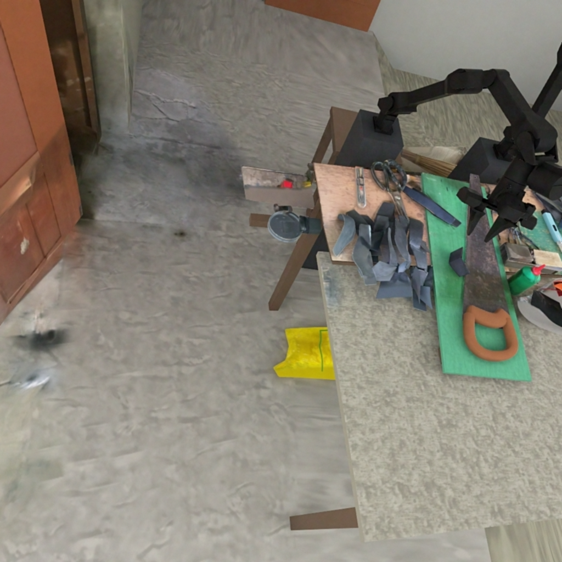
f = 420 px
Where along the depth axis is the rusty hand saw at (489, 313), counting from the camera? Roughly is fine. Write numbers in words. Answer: one hundred six centimetres
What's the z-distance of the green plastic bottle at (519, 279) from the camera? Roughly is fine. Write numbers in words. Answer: one hundred fourteen centimetres
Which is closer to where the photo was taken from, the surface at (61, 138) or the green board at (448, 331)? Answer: the green board at (448, 331)
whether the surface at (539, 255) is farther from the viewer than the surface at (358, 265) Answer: yes
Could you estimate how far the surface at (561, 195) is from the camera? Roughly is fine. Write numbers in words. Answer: ninety-one centimetres
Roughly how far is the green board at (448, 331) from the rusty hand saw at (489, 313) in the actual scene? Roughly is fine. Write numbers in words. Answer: thirteen centimetres
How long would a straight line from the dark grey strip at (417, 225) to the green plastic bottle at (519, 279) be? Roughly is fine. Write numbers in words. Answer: thirty-one centimetres
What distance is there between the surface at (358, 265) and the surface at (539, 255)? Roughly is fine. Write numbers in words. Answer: fifty-eight centimetres
